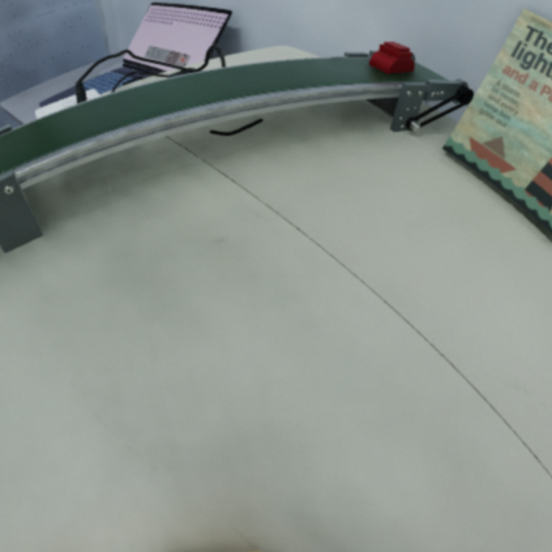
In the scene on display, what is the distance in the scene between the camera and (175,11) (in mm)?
746

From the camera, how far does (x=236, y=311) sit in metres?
0.241

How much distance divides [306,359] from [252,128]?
0.280 m

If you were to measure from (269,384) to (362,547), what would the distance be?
0.108m

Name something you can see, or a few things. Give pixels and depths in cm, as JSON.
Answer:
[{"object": "book", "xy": [514, 125], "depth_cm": 35.7}, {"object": "red block", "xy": [392, 54], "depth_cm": 39.8}]

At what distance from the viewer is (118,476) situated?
0.541ft

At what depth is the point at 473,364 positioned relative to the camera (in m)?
0.234

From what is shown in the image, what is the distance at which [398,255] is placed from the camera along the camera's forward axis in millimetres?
291

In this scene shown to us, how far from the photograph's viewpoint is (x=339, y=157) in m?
0.374

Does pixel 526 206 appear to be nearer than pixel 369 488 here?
No

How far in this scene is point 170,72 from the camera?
20.18 inches

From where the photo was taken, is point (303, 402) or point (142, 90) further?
point (142, 90)

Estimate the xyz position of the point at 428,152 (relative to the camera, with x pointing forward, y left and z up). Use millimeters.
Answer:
(413, -185, 153)

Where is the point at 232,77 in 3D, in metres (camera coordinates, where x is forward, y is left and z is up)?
(0.343, 0.037, 0.203)

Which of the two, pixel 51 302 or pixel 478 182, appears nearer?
pixel 51 302

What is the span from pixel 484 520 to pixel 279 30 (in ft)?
2.698

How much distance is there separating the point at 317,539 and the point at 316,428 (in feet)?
0.205

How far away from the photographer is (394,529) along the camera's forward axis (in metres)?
0.162
